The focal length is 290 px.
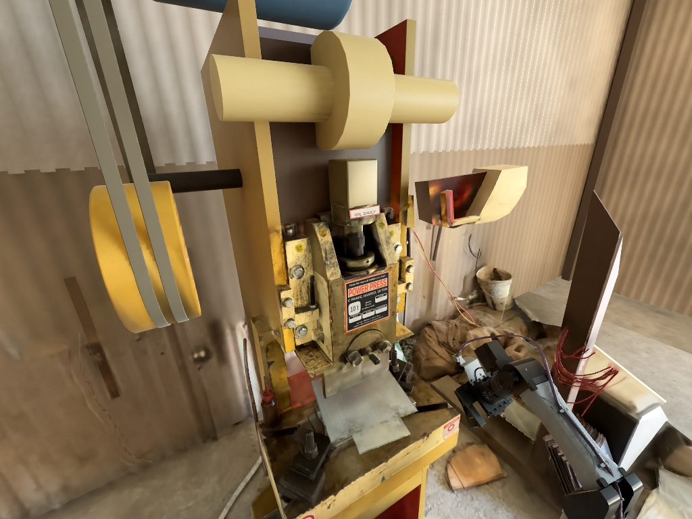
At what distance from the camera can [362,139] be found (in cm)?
47.9

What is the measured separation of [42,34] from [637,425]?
2.527m

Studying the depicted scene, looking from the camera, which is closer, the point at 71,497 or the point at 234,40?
the point at 234,40

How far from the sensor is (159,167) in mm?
1185

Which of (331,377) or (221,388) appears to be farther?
(221,388)

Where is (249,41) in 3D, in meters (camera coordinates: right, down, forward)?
(-0.137, -0.309, 0.409)

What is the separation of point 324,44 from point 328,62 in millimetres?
27

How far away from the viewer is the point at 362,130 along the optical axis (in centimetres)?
45.8

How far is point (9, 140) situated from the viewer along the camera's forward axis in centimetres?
95.3

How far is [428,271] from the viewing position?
2.179 meters

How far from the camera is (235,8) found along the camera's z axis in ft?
1.326

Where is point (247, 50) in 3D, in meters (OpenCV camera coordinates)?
(-0.140, -0.298, 0.411)

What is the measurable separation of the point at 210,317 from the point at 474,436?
1.585 metres

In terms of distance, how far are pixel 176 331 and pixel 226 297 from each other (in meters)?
0.275

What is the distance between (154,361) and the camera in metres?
1.402

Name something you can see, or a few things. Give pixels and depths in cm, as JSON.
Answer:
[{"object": "oil bottle", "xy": [271, 407], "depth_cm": 69.9}]

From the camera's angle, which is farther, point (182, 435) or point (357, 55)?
point (182, 435)

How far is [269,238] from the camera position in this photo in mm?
511
